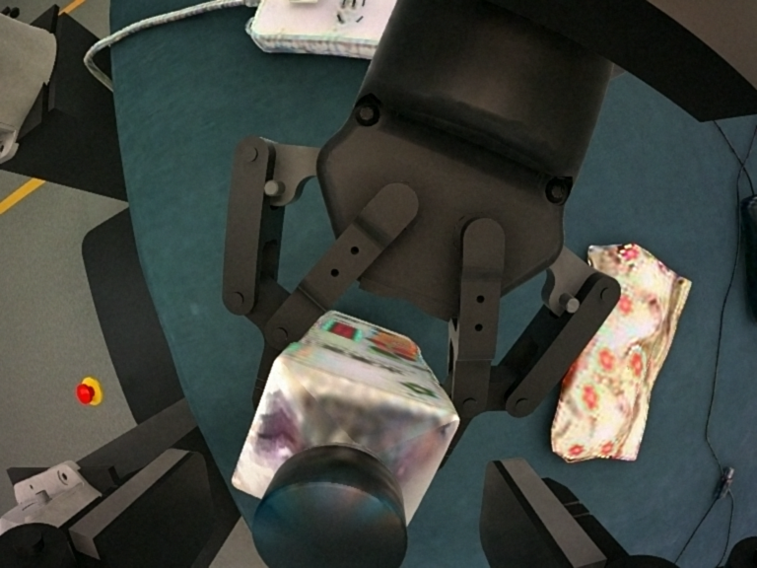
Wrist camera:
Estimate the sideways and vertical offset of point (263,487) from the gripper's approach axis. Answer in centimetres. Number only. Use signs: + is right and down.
[-2.5, 1.2]
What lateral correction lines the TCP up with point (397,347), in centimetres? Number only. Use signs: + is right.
1.7
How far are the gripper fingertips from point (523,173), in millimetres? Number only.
100
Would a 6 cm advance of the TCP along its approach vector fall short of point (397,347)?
Yep
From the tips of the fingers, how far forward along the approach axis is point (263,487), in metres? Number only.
0.025
